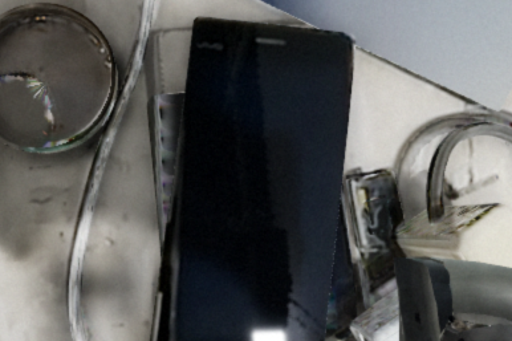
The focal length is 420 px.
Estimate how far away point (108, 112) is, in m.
0.177
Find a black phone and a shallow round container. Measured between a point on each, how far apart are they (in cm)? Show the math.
Black phone: pixel (240, 220), depth ≈ 16.8 cm
Shallow round container: pixel (31, 55), depth ≈ 18.1 cm
Offset in the image plane ≈ 11.3 cm
Depth offset = 18.1 - 16.8 = 1.3 cm
Total distance = sqrt(offset in the image plane^2 + depth offset^2) = sqrt(11.3^2 + 1.3^2) = 11.4 cm
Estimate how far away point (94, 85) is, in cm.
18.0
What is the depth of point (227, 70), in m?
0.172
